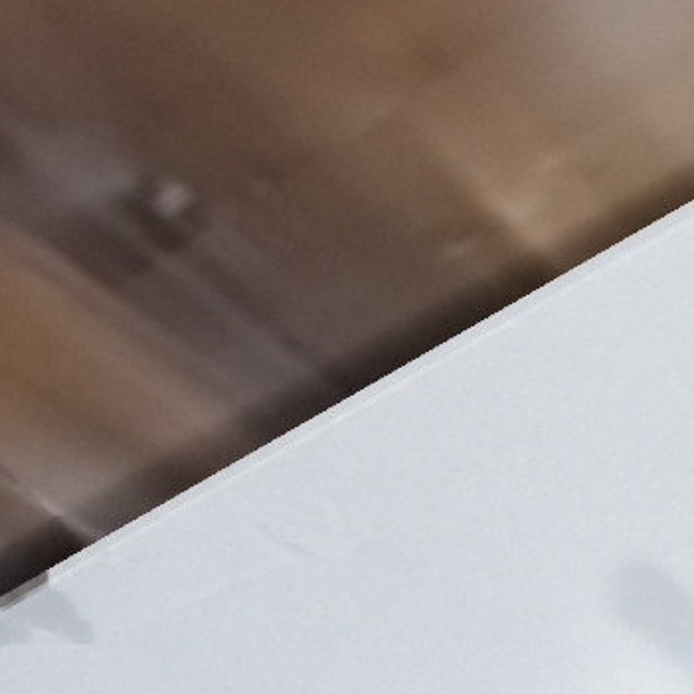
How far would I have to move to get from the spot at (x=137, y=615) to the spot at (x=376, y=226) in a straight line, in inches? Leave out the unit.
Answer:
4.7
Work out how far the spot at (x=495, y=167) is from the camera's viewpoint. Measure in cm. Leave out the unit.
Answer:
19.8
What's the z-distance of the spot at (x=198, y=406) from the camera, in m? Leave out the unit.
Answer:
0.242
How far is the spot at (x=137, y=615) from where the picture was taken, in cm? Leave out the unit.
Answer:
27.8
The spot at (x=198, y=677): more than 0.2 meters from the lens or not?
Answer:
yes
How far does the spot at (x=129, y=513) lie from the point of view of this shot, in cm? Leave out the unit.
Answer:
26.8
